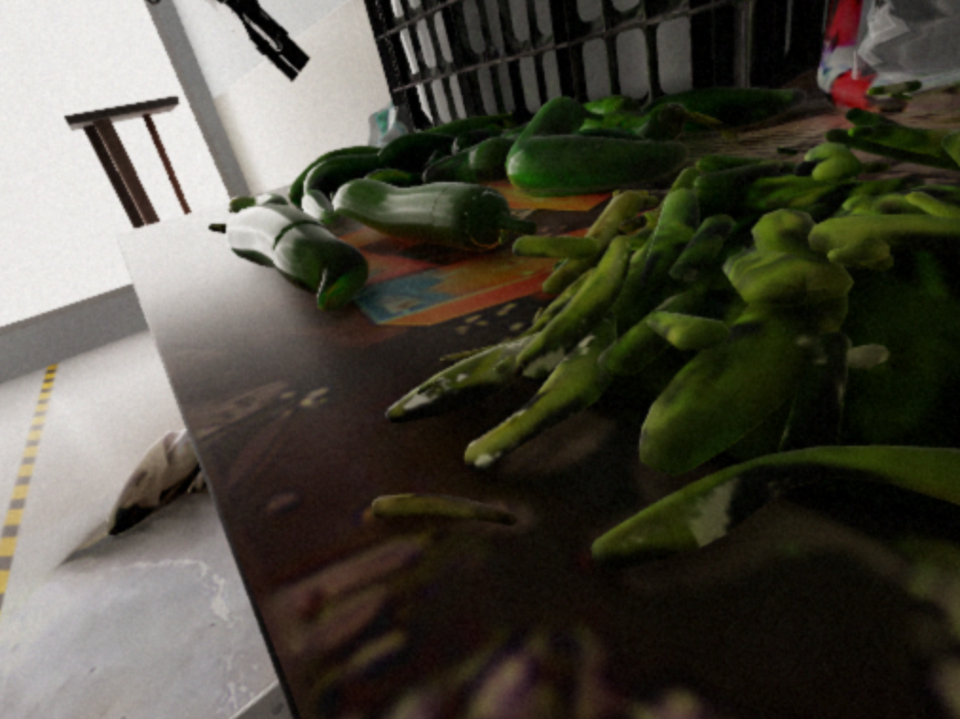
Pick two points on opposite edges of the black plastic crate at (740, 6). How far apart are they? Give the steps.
Actual size ≈ 42.6 cm
Edges: (369, 20), (823, 20)
Size in pixels = 823 − 369 = 454 px
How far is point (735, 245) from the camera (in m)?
0.098
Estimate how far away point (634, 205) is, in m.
0.132
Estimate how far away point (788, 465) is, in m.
0.053
